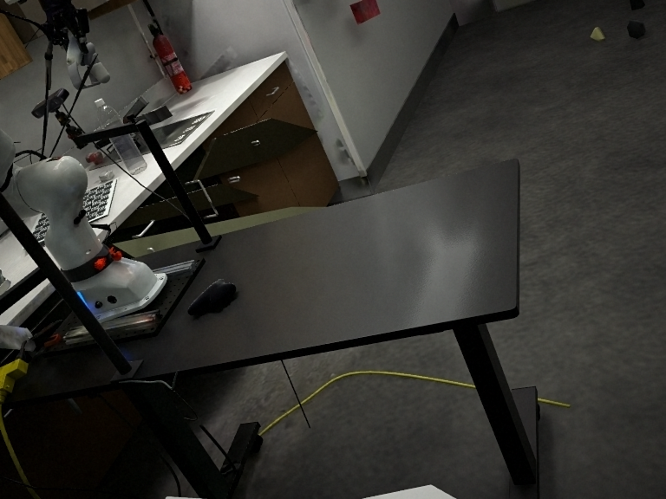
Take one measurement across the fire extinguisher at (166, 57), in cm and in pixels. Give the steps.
True size: about 36.1 cm
Edges: (149, 24), (185, 92)
Size in the image = sqrt((185 - 149)^2 + (92 - 24)^2) = 77 px
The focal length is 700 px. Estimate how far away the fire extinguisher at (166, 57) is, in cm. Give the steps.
Distance = focal length * true size / size in the image = 700 * 36.1 / 77 = 328.2 cm
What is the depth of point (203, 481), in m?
2.033
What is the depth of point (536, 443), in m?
1.829
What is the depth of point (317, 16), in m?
3.508
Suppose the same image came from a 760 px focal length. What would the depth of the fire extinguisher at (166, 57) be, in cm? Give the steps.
Distance = focal length * true size / size in the image = 760 * 36.1 / 77 = 356.3 cm
